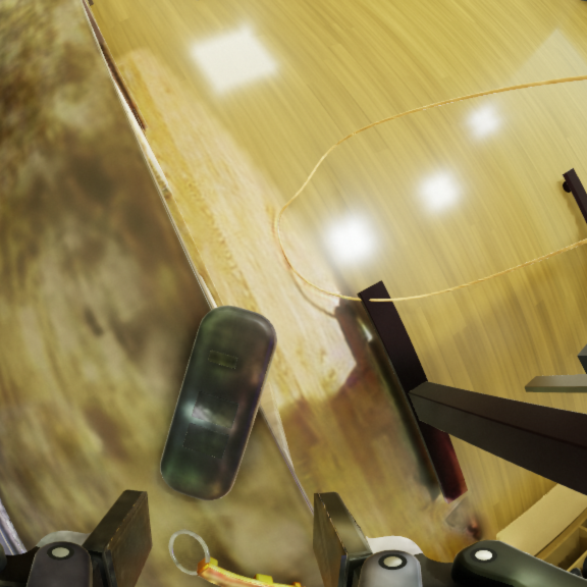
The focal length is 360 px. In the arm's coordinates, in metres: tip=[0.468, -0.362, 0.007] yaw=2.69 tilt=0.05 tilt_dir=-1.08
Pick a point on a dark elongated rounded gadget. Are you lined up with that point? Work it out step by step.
Dark elongated rounded gadget: at (211, 451)
Going straight down, the gripper lands at: (240, 462)
Gap right in the image: about -0.013 m
Gap up in the image: about 0.006 m
Image right, in the arm's axes = (cos(yaw), sin(yaw)) = (cos(2.69), sin(2.69)) = (-0.900, 0.436)
Image up, in the arm's axes = (-sin(yaw), cos(yaw)) = (-0.436, -0.900)
Move = gap right * image right + gap up * image up = -0.013 * (-0.900, 0.436) + 0.006 * (-0.436, -0.900) = (0.009, -0.011) m
New position = tip + move = (0.468, -0.362) + (0.009, -0.011) = (0.477, -0.373) m
Length of the move = sqrt(0.009^2 + (-0.011)^2) = 0.014 m
Lined up (within 0.02 m)? 0.014 < 0.02, so yes
